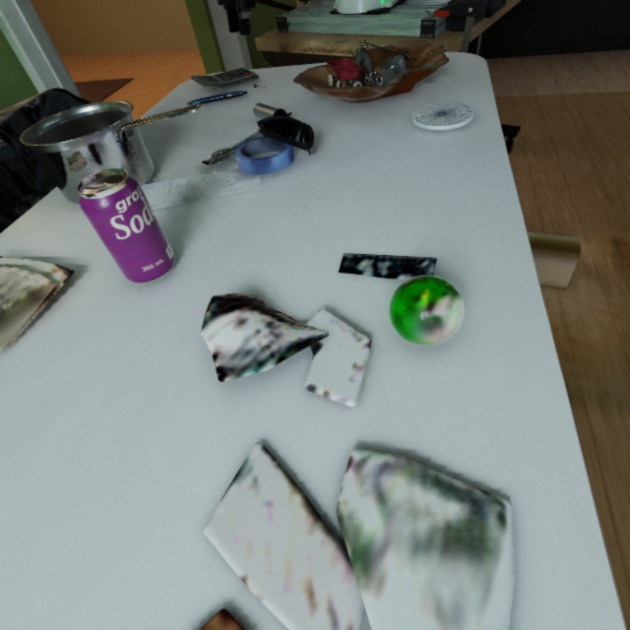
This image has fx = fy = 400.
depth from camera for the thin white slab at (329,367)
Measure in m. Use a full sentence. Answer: From the lens, the thin white slab at (329,367) is about 0.365 m away.
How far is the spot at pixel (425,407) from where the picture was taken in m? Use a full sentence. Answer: In this image, the depth of the spot at pixel (425,407) is roughly 0.333 m.
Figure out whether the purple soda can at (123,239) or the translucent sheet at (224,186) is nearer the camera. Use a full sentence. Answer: Of the translucent sheet at (224,186) and the purple soda can at (123,239), the shallower in depth is the purple soda can.
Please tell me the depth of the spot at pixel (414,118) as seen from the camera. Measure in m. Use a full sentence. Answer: The spot at pixel (414,118) is at a depth of 0.700 m.
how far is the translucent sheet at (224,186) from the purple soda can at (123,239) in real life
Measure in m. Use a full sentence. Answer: From the purple soda can at (123,239) to the translucent sheet at (224,186) it is 0.239 m.
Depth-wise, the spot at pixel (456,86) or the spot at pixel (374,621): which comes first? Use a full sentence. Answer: Between the spot at pixel (374,621) and the spot at pixel (456,86), the nearer to the camera turns out to be the spot at pixel (374,621).
